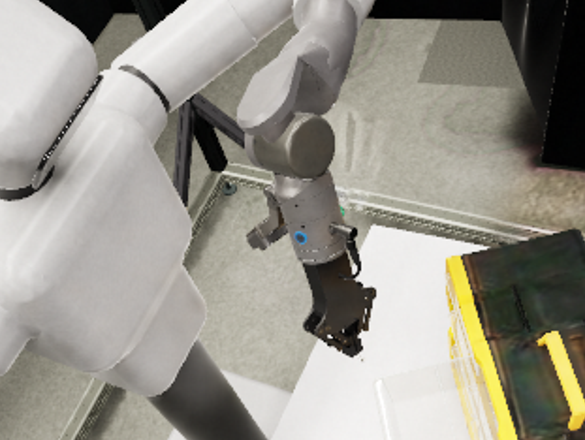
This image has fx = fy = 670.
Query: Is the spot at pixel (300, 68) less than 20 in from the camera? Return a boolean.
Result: False
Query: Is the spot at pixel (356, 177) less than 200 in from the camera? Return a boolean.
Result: True
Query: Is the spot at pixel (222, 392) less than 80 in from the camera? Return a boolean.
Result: True
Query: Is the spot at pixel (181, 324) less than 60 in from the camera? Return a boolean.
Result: True
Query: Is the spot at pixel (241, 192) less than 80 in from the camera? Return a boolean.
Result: False
